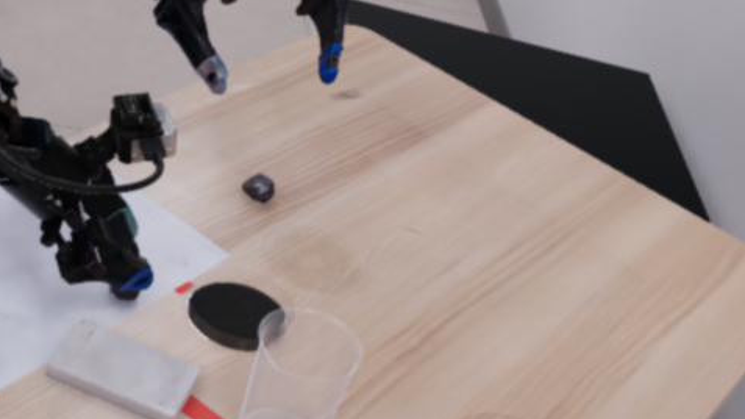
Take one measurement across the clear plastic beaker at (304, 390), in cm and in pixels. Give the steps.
Physical size ≈ 6.6 cm
Endpoints: (250, 378), (340, 398)
Size in pixels = √((340 − 250)² + (398 − 378)²) = 92 px
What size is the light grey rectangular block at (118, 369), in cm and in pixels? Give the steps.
Physical size ≈ 10.3 cm
Endpoints: (61, 345), (187, 398)
Size in pixels = √((187 − 61)² + (398 − 345)²) = 137 px
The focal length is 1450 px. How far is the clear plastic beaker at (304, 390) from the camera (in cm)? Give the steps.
Distance from the camera = focal length × physical size / size in pixels = 1450 × 6.6 / 92 = 104.0 cm
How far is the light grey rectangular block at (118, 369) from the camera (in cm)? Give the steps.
Distance from the camera = focal length × physical size / size in pixels = 1450 × 10.3 / 137 = 109.0 cm
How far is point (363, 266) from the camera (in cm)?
129.9
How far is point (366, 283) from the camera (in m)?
1.278
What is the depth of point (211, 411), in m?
1.086
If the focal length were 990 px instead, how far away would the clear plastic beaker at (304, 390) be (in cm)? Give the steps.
Distance from the camera = focal length × physical size / size in pixels = 990 × 6.6 / 92 = 71.0 cm
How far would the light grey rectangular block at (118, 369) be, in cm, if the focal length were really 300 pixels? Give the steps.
Distance from the camera = focal length × physical size / size in pixels = 300 × 10.3 / 137 = 22.6 cm
